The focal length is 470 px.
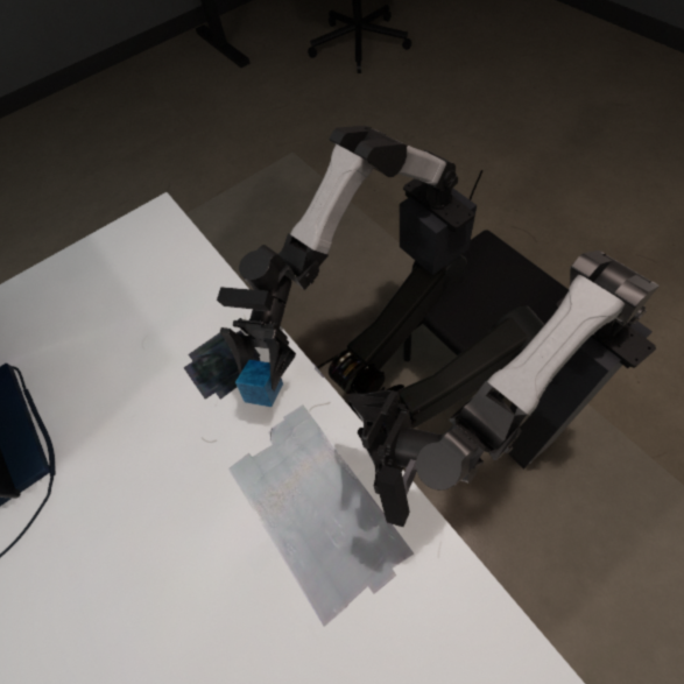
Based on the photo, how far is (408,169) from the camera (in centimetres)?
95.2

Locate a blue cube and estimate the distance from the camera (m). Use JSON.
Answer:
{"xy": [256, 387], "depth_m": 0.836}

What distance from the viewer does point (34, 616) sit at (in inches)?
32.22

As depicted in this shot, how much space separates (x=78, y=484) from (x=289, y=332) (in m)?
1.116

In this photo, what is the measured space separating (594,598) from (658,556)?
0.801 ft

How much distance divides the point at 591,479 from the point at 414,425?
753 millimetres

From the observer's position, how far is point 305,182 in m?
2.403

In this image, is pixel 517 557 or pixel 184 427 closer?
pixel 184 427

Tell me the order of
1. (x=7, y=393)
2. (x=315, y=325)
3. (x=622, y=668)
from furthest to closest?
1. (x=315, y=325)
2. (x=622, y=668)
3. (x=7, y=393)

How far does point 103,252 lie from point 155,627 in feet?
2.961

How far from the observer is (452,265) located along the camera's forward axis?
1316 millimetres

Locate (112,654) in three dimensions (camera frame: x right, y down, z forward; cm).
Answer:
(-37.8, 51.5, 77.6)

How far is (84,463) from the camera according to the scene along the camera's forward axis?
0.951 m

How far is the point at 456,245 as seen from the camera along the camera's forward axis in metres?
1.265

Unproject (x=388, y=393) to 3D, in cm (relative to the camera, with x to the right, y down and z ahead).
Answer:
(7.0, 7.6, 69.7)

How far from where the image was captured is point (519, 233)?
208.7 centimetres

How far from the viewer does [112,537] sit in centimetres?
87.1

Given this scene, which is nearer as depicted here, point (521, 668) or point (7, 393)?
point (521, 668)
